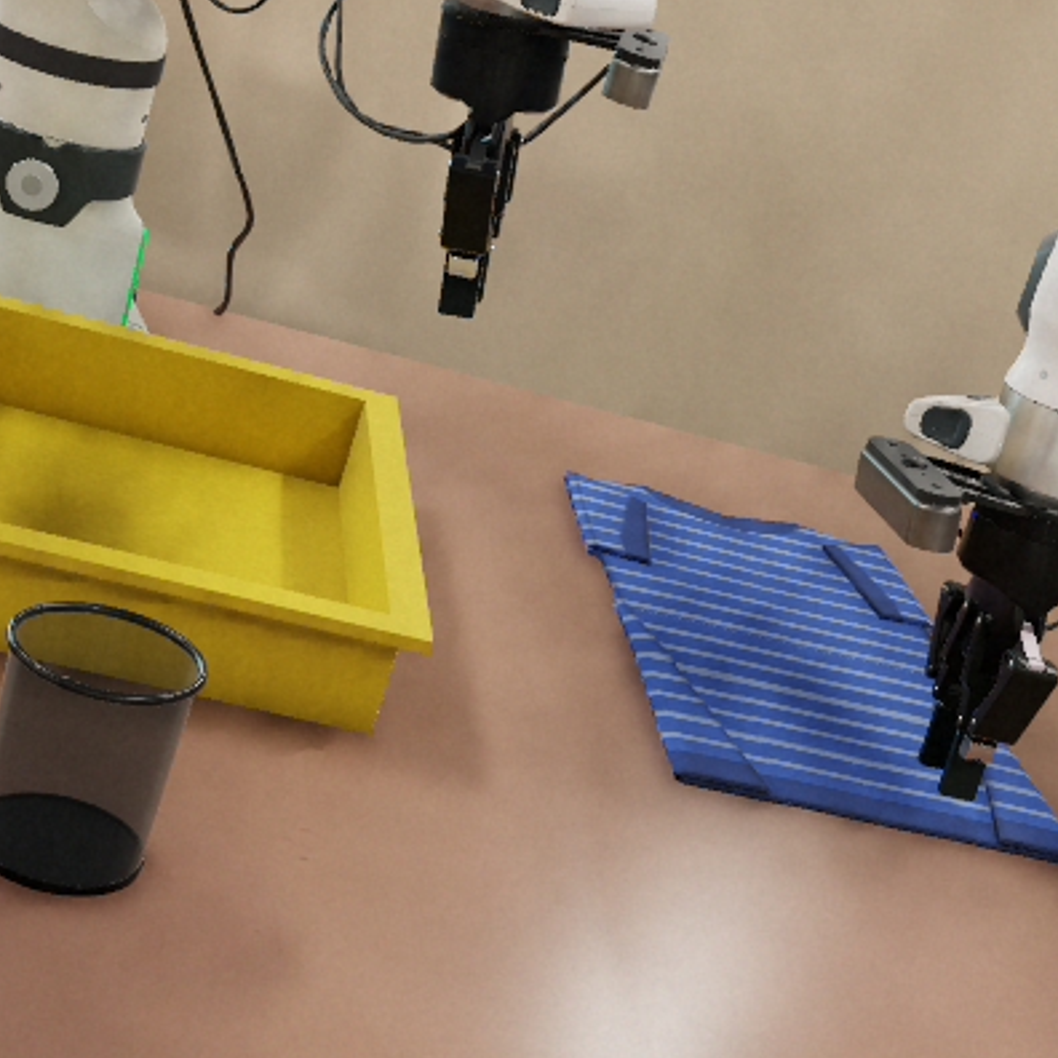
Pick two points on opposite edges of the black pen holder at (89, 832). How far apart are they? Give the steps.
True size ≈ 13.3 cm
Edge pixels: (59, 894), (116, 606)
Size in the image = √((116 - 59)² + (894 - 606)²) = 294 px
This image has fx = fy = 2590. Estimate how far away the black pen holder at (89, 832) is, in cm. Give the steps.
Depth = focal length × true size / size in the image = 2590 × 13.3 / 294 = 117.2 cm
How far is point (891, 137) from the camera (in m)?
2.73
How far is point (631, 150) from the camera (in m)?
2.69
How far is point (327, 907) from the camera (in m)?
1.21
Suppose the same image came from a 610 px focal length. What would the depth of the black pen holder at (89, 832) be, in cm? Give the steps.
Depth = focal length × true size / size in the image = 610 × 13.3 / 294 = 27.6 cm
